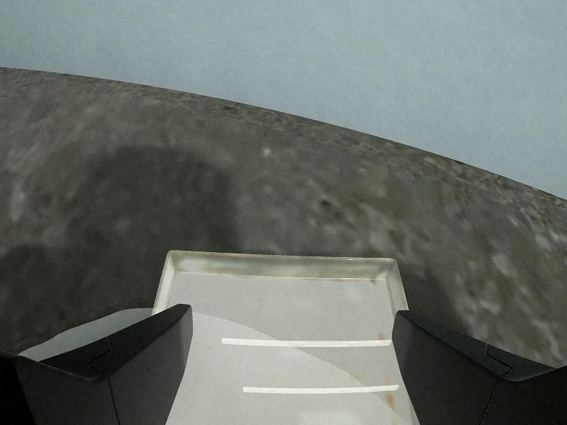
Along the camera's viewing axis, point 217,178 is 0.187 m out.
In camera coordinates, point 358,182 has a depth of 0.191 m.
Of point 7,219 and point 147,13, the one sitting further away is point 147,13.
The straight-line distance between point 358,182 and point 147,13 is 0.192 m.
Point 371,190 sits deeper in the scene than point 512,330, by 0.060 m.
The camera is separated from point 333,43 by 0.200 m.
